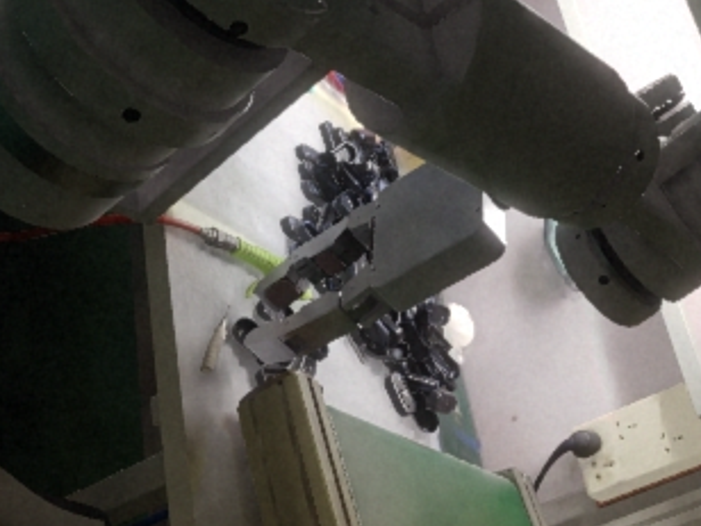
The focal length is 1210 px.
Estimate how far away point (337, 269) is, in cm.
123.2
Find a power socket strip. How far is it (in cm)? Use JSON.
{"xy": [656, 426], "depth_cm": 147.5}
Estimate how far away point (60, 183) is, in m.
0.533
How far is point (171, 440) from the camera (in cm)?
110.6
